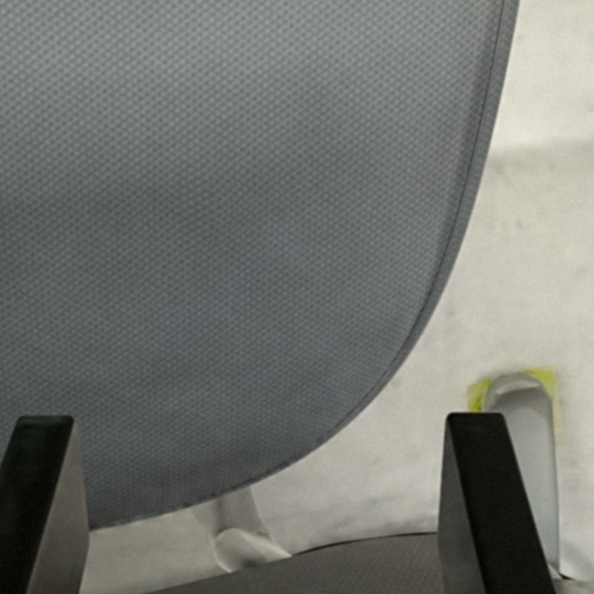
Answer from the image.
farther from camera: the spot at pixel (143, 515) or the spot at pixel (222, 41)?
spot at pixel (143, 515)
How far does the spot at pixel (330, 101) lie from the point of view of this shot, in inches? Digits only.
14
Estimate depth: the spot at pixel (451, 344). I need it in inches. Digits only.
43
